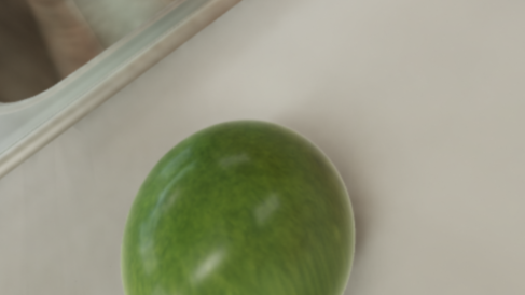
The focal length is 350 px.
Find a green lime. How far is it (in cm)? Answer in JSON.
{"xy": [279, 236], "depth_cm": 6.7}
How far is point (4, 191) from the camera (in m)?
0.166
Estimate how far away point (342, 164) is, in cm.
12.8
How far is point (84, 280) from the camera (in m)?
0.130
